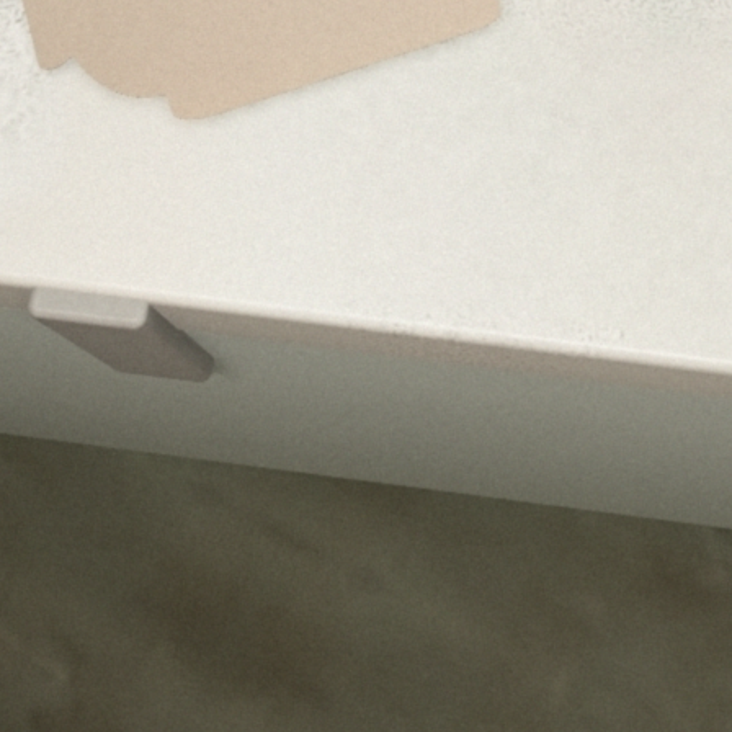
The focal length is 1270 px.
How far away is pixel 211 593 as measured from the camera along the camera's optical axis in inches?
56.89

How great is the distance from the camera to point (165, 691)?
1.431 meters

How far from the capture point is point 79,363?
86.0 centimetres

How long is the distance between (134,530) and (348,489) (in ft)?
0.790

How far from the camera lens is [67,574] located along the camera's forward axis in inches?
57.78

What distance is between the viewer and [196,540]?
1.458m

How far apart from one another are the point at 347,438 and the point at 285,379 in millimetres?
257

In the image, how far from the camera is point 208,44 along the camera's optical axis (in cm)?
64.1

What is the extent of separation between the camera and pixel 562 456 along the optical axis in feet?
3.177

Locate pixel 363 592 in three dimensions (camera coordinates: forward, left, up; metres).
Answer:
(1.426, 0.000, -0.242)

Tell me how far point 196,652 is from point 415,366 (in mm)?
828

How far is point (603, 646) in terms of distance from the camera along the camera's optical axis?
138.6 cm

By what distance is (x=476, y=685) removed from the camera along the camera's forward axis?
54.89 inches

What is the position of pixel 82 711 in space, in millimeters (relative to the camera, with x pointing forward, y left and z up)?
(1437, 297, -361)

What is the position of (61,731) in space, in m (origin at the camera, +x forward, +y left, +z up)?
(1.436, 0.318, -0.379)
